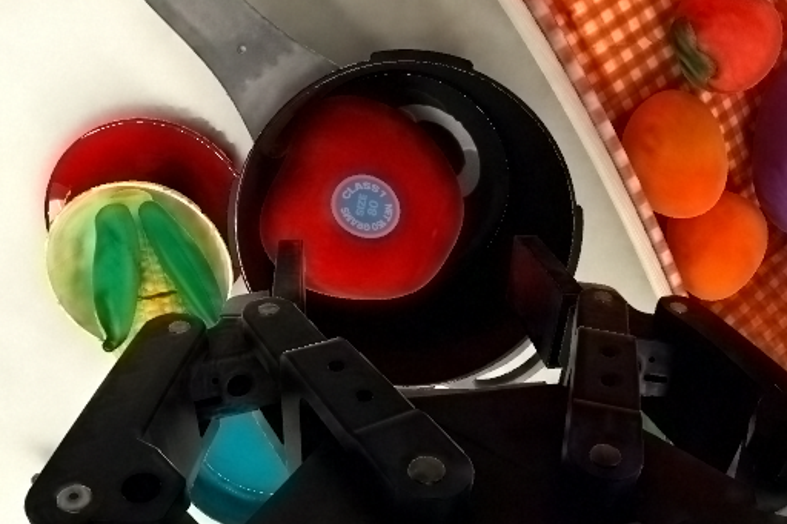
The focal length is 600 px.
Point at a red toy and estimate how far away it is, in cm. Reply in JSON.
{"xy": [395, 197], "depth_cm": 19.5}
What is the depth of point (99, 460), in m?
0.08
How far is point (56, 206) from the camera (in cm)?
25.6
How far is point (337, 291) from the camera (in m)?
0.21
